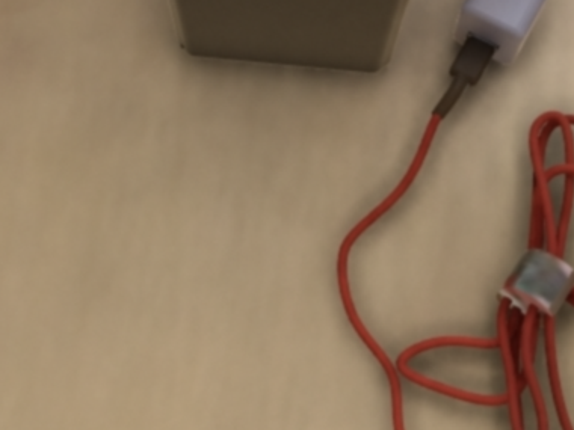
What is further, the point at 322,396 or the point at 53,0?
the point at 53,0

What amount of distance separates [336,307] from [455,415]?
5.8 cm

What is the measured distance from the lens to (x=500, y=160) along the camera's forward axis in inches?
18.92

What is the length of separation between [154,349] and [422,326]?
0.098m

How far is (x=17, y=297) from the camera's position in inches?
18.17

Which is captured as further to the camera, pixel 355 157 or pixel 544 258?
pixel 355 157

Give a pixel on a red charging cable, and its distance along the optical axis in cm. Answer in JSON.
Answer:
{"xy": [536, 269], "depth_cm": 44.1}

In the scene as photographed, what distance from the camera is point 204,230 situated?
1.544 feet

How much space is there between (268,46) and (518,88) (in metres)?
0.099

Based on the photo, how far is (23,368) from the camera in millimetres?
454

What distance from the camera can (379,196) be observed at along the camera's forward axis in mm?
475

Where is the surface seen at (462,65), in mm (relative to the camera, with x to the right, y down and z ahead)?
(66, -56, 477)

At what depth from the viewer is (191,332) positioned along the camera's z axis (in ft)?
1.505

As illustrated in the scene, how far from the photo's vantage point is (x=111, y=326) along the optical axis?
45.9 cm

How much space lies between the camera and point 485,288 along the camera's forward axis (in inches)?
18.32

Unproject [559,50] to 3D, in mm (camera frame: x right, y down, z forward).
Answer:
(106, -64, 495)

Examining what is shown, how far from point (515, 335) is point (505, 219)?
45 mm

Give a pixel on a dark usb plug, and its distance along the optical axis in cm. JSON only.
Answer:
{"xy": [482, 50], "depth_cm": 47.8}

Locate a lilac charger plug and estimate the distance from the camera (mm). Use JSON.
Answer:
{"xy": [487, 14], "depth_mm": 467}
